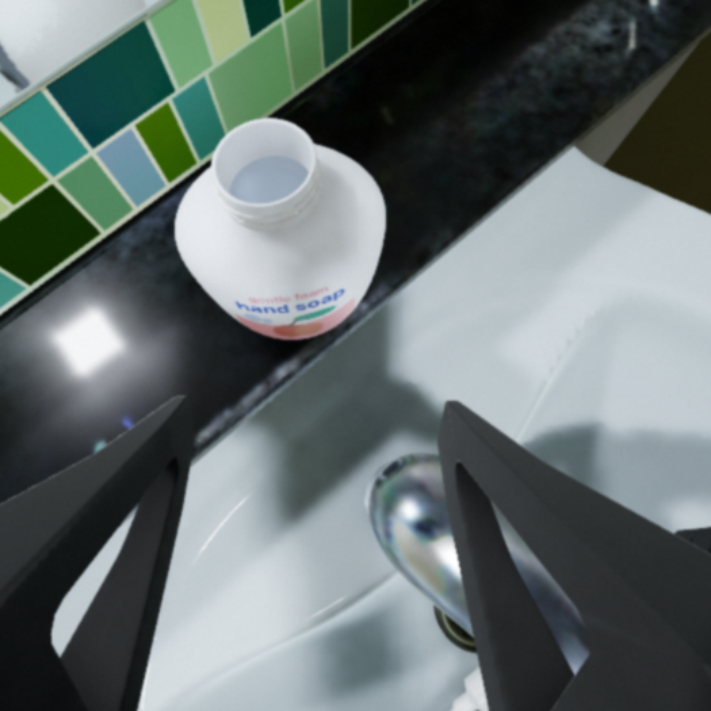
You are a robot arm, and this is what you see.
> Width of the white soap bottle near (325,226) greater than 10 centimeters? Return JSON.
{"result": false}
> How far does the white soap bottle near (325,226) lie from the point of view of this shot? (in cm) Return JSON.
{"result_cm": 16.6}
